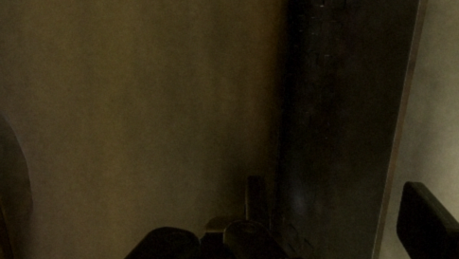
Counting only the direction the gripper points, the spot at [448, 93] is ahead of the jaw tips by 5.4 centimeters.
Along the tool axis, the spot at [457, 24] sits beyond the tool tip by 5.6 centimeters.
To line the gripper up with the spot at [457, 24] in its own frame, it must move 5.8 centimeters up.
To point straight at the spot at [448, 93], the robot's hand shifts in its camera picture up.
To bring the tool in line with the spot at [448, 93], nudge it right.
